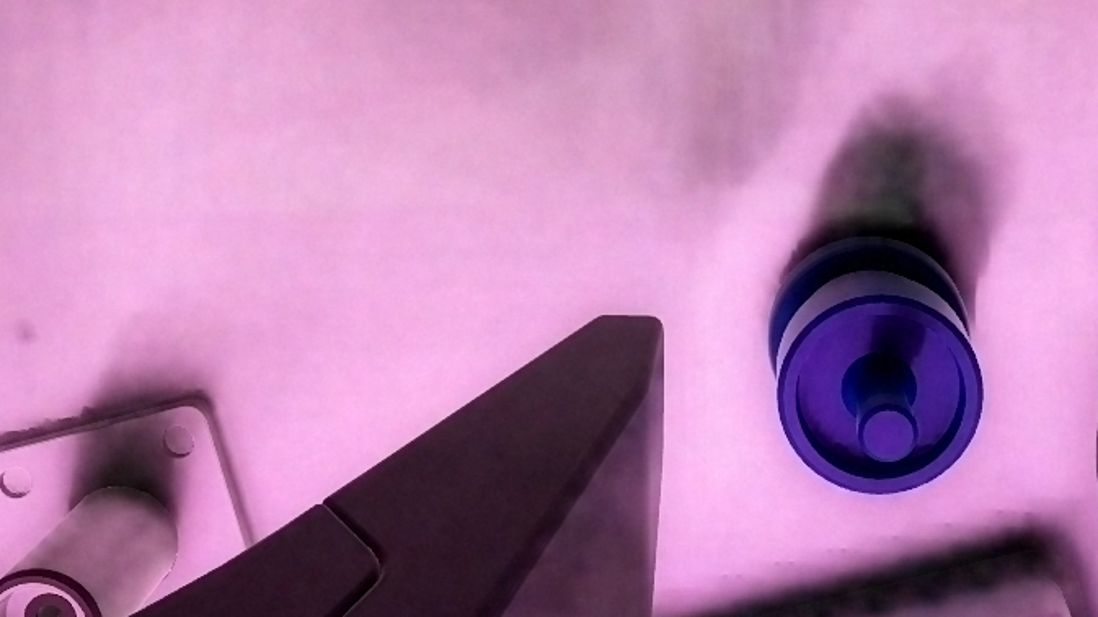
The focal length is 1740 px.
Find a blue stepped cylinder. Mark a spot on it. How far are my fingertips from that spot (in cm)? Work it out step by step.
Where the fingertips would meet: pixel (880, 401), depth ~ 11.1 cm
Blue stepped cylinder: pixel (870, 356), depth ~ 11.4 cm
Forward = object depth - fingertip depth = 11.4 - 11.1 = 0.3 cm
Right of the fingertips ~ 0.0 cm
Down from the fingertips ~ -0.2 cm
Total distance = sqrt(forward**2 + right**2 + down**2) = sqrt(0.3**2 + 0.0**2 + (-0.2)**2) = 0.4 cm
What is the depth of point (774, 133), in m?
0.13
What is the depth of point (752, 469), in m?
0.13
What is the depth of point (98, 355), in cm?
12.8
